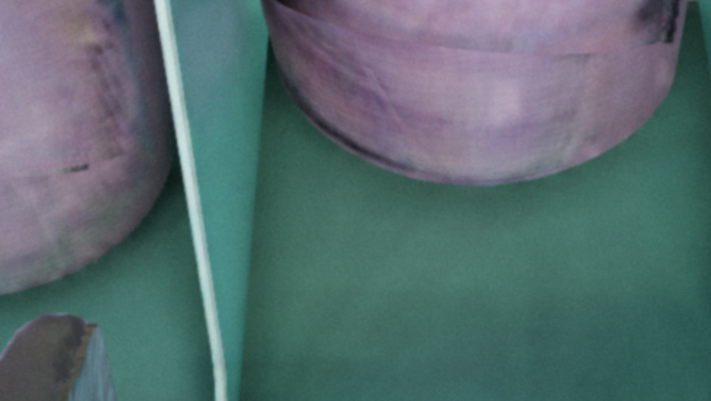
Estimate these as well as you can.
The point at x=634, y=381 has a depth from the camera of 17.3 centimetres.
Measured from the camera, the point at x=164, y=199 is 19.2 centimetres away.
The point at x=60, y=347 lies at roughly 9.8 centimetres from the camera.
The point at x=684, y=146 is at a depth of 19.5 centimetres.
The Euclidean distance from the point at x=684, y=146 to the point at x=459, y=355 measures 4.2 centimetres.
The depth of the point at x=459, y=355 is 17.7 centimetres.
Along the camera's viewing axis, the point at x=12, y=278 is 17.5 centimetres out.
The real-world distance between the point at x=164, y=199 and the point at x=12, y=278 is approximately 2.4 centimetres.
